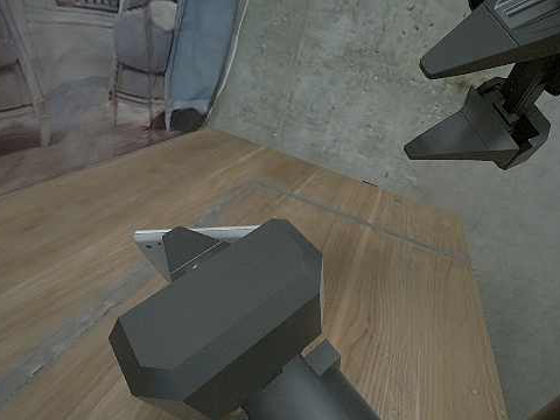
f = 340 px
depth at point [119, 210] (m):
0.560
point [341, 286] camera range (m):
0.513
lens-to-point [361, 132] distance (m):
0.868
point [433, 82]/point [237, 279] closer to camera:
point [237, 279]
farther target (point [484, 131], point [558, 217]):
point [558, 217]
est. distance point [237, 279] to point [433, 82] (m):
0.822
